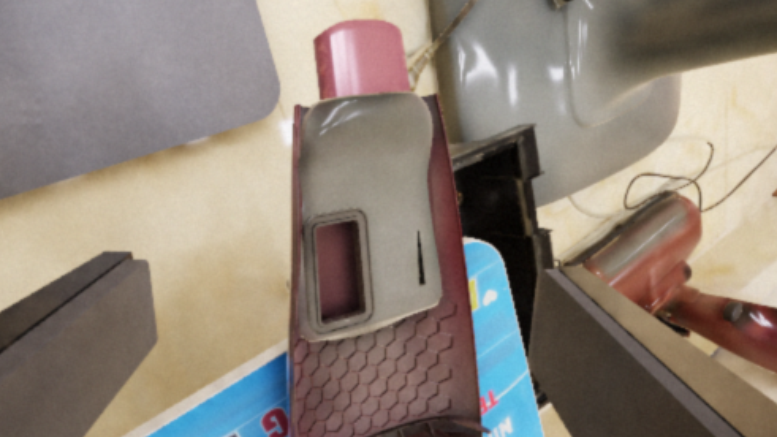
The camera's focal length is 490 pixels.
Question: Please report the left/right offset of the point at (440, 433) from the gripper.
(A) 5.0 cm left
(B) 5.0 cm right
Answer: B

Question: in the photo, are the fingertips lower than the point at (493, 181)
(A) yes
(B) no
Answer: A

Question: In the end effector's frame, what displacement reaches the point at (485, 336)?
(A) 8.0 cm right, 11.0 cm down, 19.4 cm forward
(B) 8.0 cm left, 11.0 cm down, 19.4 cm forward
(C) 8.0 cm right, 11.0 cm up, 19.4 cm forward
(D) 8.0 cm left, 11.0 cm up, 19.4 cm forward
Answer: A

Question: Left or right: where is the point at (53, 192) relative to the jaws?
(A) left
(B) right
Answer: A

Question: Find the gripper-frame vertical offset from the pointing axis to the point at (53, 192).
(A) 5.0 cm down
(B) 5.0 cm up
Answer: A

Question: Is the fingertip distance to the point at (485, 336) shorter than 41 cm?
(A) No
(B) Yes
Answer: B

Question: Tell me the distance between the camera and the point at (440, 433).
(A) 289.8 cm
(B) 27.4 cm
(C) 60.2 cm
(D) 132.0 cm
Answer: B

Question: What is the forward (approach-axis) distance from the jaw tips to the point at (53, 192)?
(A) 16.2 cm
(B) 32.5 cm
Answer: B

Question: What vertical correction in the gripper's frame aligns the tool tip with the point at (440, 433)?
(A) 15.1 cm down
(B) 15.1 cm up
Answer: A

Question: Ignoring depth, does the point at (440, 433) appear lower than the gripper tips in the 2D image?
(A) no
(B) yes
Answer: B

